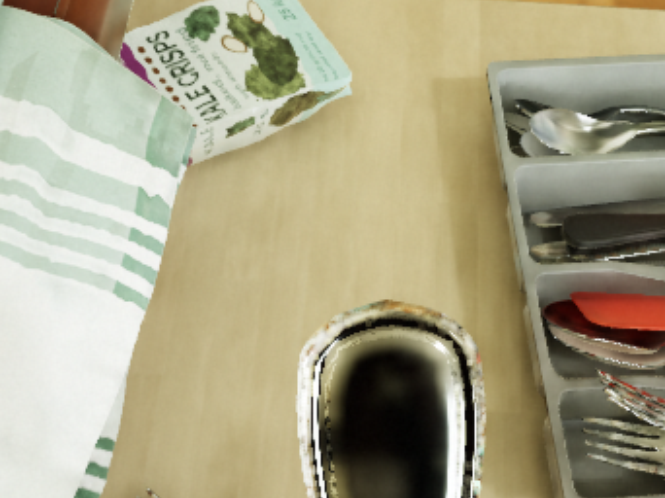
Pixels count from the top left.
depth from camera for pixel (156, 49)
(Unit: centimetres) 51.2 centimetres
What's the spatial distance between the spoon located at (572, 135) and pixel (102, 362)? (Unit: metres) 0.304 metres
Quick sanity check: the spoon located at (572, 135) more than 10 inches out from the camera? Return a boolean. true
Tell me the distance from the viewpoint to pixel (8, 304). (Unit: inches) 11.9 inches
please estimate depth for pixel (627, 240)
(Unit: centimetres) 47.4 centimetres
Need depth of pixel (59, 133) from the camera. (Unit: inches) 13.3 inches
